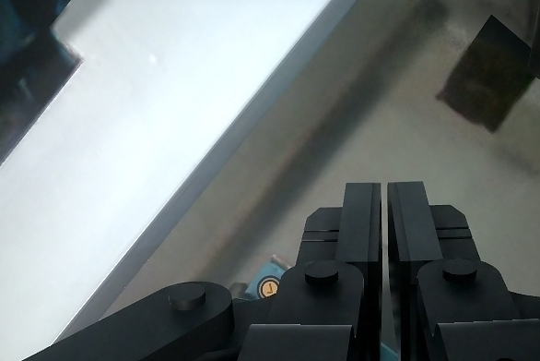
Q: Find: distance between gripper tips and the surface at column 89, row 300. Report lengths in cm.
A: around 25.6 centimetres
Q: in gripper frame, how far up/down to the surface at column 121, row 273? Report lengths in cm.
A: down: 11.1 centimetres
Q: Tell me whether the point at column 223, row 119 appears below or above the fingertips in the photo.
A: above
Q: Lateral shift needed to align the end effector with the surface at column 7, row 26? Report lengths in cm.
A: left: 18.0 centimetres
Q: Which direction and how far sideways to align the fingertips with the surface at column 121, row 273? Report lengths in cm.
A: left: 11.9 centimetres
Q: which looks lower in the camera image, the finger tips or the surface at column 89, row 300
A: the surface at column 89, row 300
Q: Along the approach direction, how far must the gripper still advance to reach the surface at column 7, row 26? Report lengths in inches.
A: around 10.3 inches
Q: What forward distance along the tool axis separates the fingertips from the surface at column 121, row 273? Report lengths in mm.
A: around 199 millimetres
